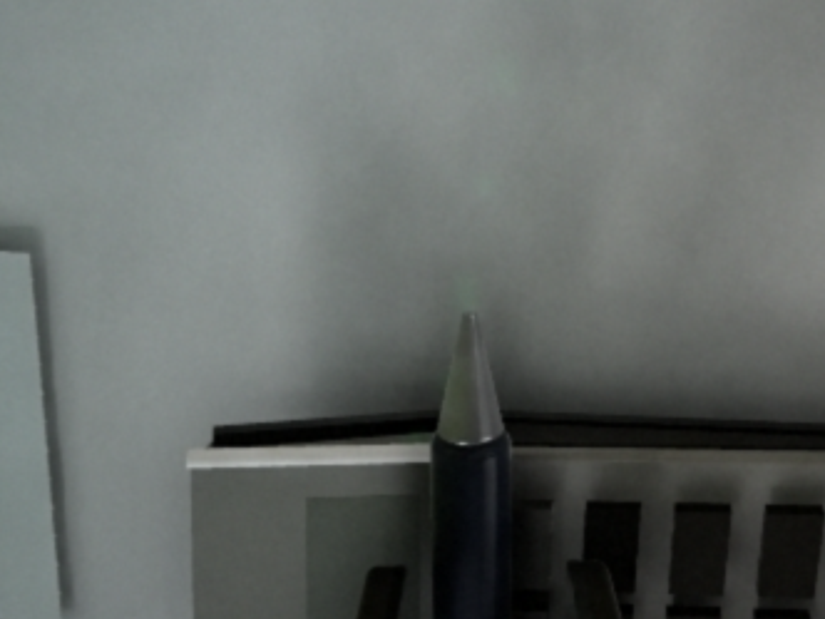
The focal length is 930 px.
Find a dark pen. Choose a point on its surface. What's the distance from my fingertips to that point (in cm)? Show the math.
Where the fingertips would meet: at (487, 618), depth ~ 14.8 cm
Dark pen: at (470, 428), depth ~ 13.8 cm
Forward = object depth - fingertip depth = 13.8 - 14.8 = -1.0 cm
Right of the fingertips ~ -0.2 cm
Down from the fingertips ~ -3.3 cm
Distance = sqrt(forward**2 + right**2 + down**2) = sqrt((-1.0)**2 + (-0.2)**2 + (-3.3)**2) = 3.5 cm
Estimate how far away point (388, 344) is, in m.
0.167
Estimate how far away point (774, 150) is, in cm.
14.8
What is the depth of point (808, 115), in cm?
14.6
